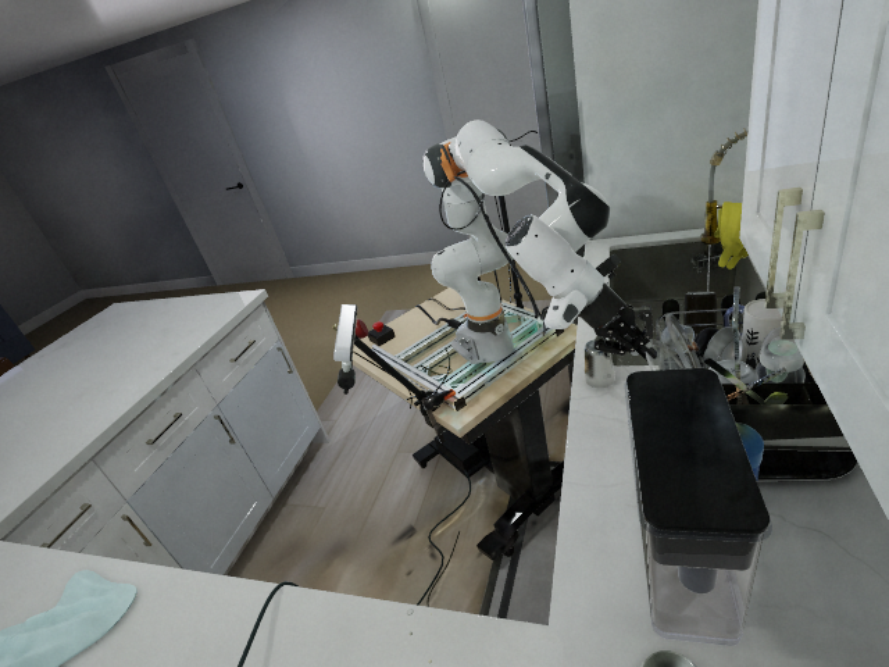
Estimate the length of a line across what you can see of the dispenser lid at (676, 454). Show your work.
Real size ≈ 13.0 cm
Edge pixels: (636, 460), (744, 446)
Apparent size = √((744 − 636)² + (460 − 446)²) = 109 px
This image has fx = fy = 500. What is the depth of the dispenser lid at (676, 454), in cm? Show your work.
Distance from the camera = focal length × real size / apparent size = 500 × 13.0 / 109 = 59.6 cm
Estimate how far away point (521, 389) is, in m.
1.563
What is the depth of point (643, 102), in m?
1.563
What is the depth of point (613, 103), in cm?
158.7
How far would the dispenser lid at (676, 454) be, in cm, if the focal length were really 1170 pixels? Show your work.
Distance from the camera = focal length × real size / apparent size = 1170 × 13.0 / 109 = 139.5 cm
